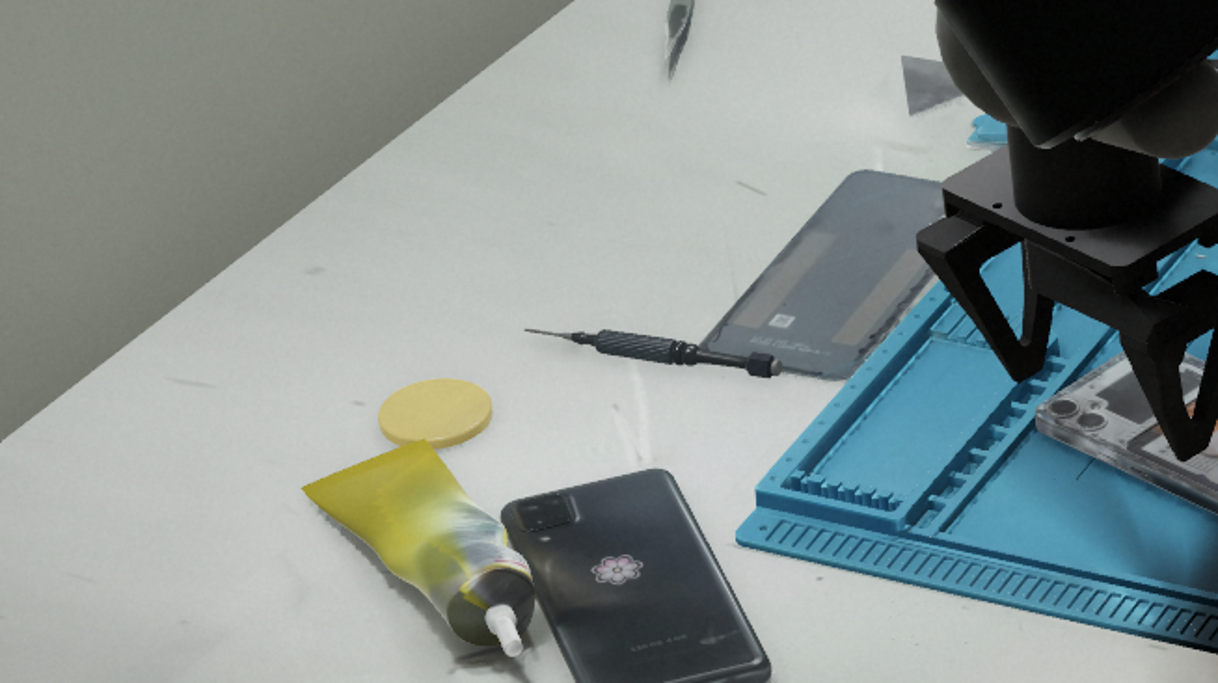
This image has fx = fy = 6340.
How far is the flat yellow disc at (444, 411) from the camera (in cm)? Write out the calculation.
True size ≈ 5.0 cm
Opposite edges: (378, 423), (491, 404)
Size in pixels = √((491 − 378)² + (423 − 404)²) = 115 px
Distance from the camera = focal length × true size / size in pixels = 6340 × 5.0 / 115 = 275.7 cm
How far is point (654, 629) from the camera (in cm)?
260.1
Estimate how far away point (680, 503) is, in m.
2.680
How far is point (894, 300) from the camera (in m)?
2.818
